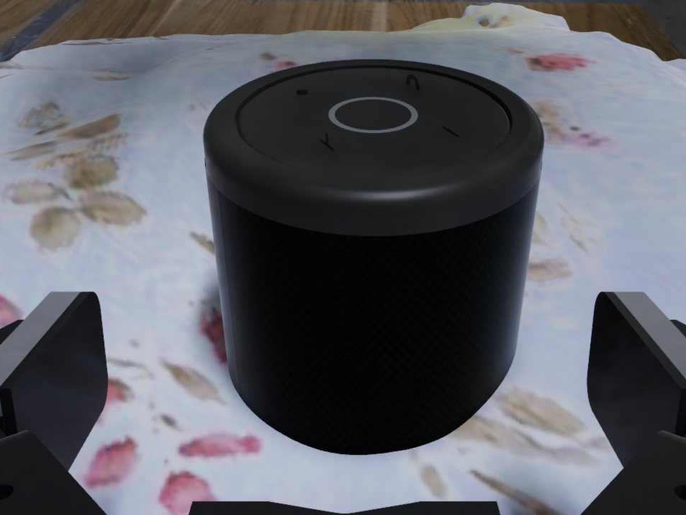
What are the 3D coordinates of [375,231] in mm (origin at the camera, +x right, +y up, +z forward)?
(6, 5, 161)

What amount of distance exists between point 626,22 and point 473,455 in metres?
0.535

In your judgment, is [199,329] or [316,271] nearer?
[316,271]

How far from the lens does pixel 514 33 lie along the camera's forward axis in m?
0.408

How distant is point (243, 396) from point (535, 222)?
0.115 meters

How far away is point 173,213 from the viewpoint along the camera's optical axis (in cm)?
28.4

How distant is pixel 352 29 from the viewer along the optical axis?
0.621 m

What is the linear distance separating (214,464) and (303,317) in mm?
49

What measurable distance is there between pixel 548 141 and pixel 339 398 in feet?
0.525

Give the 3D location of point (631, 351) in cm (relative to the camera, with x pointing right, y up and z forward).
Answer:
(4.3, -1.4, 12.1)

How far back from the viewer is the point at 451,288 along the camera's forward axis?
17.2cm

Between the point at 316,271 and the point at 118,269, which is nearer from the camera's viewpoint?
the point at 316,271

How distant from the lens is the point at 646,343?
0.378ft

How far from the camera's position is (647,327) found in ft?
0.396

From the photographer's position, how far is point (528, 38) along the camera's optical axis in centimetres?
39.2

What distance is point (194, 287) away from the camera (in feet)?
0.834

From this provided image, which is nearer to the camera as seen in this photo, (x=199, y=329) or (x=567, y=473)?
(x=567, y=473)
